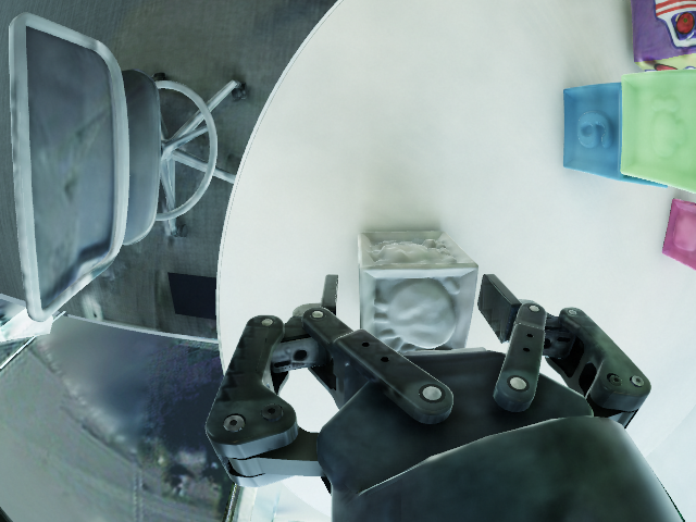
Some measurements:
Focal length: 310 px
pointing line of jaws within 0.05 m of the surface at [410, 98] No.
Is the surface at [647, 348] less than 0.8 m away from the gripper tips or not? Yes.
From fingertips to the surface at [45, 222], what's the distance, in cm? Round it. ~45 cm.
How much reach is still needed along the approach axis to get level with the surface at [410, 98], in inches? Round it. ~1 in.
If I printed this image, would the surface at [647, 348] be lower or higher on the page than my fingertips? Lower.
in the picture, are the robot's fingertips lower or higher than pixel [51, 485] Higher.
